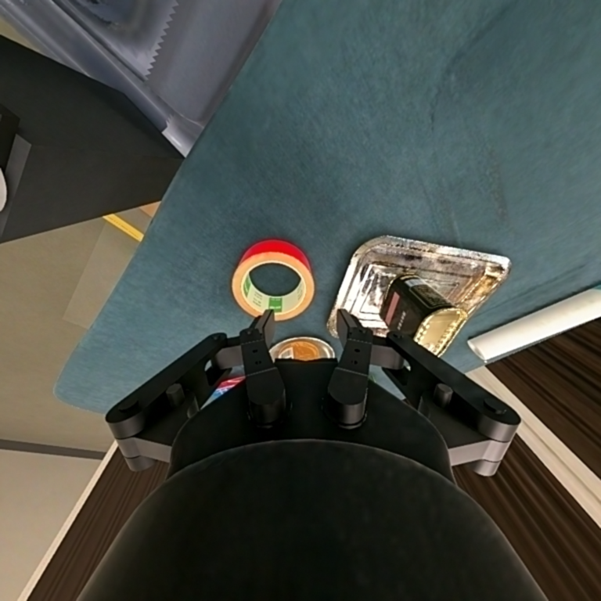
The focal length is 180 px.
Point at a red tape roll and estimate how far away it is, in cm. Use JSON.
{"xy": [291, 307], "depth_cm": 24.9}
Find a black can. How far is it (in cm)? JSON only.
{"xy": [436, 325], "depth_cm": 22.1}
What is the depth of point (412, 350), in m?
0.090
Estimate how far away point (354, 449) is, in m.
0.027
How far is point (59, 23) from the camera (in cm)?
32.0
